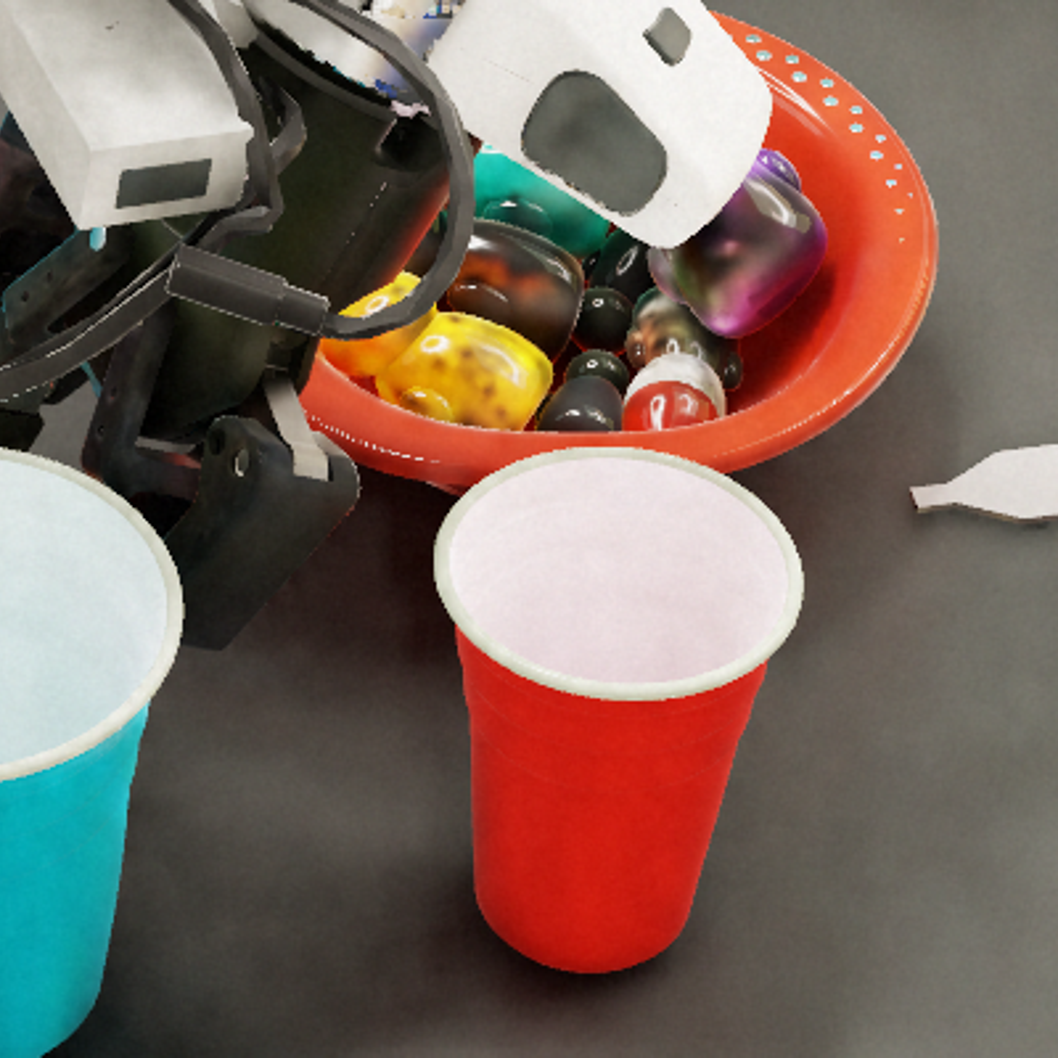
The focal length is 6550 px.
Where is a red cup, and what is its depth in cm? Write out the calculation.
Location: (548, 554)
Edge pixels: (601, 447), (666, 946)
Span in the image = sqrt((666 - 601)^2 + (946 - 447)^2) = 503 px
Physical span ≈ 11.0 cm
Depth = focal length * physical span / span in the image = 6550 * 11.0 / 503 = 143.2 cm
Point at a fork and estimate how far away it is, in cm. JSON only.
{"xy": [1030, 493], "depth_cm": 153.5}
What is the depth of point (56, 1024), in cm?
138.7
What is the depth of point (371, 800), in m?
1.46
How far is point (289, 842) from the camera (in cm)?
144.6
